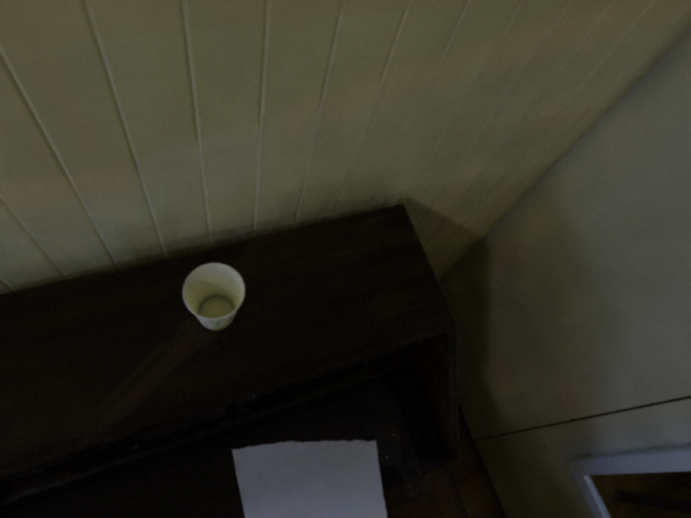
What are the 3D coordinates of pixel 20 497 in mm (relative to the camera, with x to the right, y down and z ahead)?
(-580, 426, 886)

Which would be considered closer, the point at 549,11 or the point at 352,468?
the point at 549,11

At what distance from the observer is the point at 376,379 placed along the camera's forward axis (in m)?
1.107

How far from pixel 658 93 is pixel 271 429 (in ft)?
3.221

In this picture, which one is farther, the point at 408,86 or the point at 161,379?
the point at 161,379

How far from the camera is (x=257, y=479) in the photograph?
975 mm

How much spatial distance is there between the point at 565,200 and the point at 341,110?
0.714 metres

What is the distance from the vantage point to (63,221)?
2.348ft

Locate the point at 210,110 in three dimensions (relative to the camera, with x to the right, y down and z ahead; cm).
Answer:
(-16.6, -18.4, 61.4)

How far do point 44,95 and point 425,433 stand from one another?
906 mm

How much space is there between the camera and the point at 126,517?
2.978 feet

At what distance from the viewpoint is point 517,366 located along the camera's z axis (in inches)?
59.96

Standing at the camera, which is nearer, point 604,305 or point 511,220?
point 604,305

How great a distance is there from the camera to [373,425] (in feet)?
3.491

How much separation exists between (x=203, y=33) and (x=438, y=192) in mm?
689

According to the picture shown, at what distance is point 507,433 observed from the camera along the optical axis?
5.467ft

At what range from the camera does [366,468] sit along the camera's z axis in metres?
1.021
